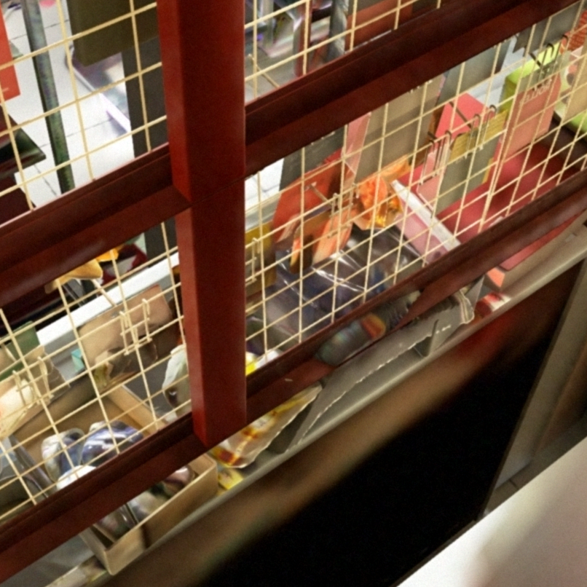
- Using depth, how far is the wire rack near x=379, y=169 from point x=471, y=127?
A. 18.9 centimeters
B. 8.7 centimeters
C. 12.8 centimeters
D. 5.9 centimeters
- C.
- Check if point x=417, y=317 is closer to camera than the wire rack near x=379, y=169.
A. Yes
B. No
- B.
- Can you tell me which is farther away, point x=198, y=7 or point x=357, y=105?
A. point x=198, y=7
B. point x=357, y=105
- B.
